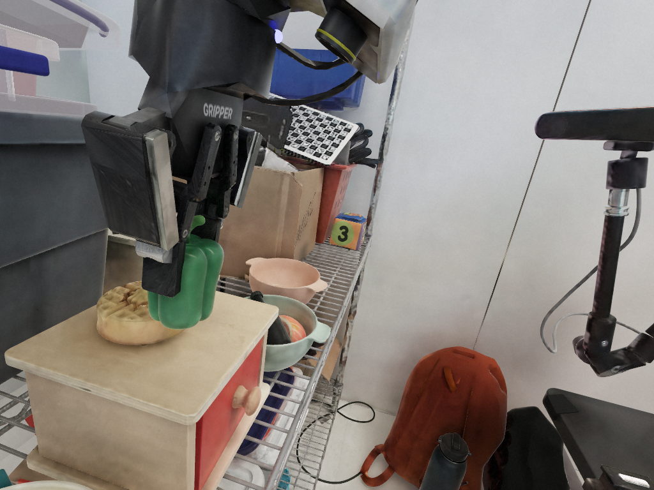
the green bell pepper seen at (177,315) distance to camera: 21.2 centimeters
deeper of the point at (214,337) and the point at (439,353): the point at (439,353)
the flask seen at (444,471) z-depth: 87.0 centimeters
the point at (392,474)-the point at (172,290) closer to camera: the point at (172,290)
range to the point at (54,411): 24.3 centimeters
